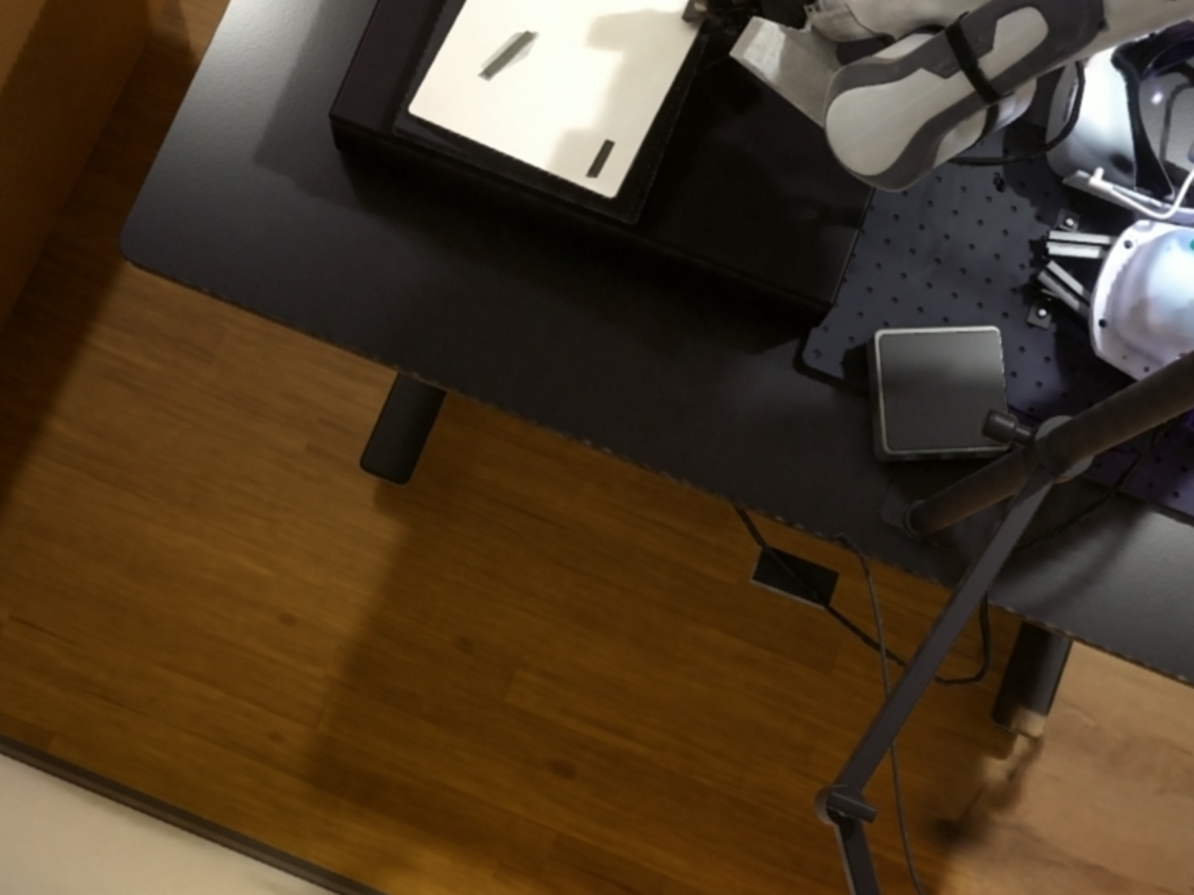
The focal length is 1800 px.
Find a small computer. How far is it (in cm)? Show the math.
Pixel: (935, 412)
Opposite edges: (870, 396), (1006, 390)
Size in the image = sqrt((1006 - 870)^2 + (396 - 390)^2) = 136 px
True size ≈ 12.2 cm
Depth = focal length * true size / size in the image = 1800 * 12.2 / 136 = 161.5 cm
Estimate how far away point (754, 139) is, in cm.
161.9
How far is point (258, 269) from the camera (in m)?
1.654
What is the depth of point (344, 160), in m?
1.680
